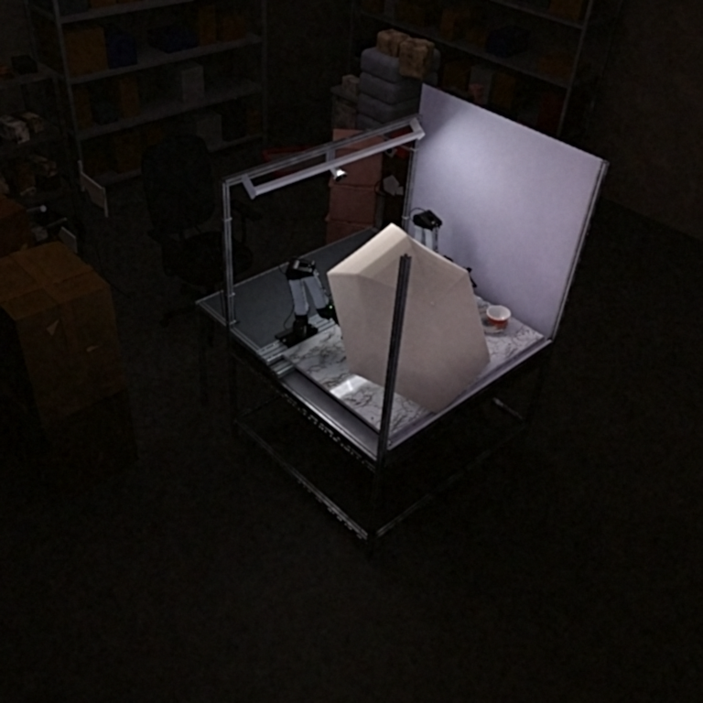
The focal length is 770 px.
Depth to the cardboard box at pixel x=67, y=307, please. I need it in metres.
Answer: 3.23 m
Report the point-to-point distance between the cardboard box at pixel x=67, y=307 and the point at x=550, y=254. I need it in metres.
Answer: 2.20 m
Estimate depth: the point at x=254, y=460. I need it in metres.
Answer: 4.10 m
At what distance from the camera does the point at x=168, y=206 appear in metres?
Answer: 4.64 m
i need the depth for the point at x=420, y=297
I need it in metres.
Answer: 3.36 m
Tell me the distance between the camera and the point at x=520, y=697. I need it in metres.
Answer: 3.19 m
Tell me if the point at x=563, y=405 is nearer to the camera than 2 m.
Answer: No
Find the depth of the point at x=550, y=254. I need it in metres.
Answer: 3.69 m
